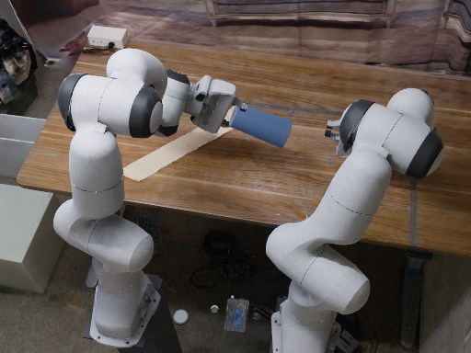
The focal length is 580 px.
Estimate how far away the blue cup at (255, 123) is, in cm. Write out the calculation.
Actual size ≈ 17.7 cm
Edges: (231, 115), (288, 134)
Size in pixels = sqrt((288 - 231)^2 + (134 - 115)^2) = 60 px
Distance = focal length * actual size / size in pixels = 580 * 17.7 / 60 = 171.1 cm
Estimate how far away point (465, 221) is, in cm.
172.6
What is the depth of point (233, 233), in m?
2.725
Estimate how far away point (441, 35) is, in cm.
200.9
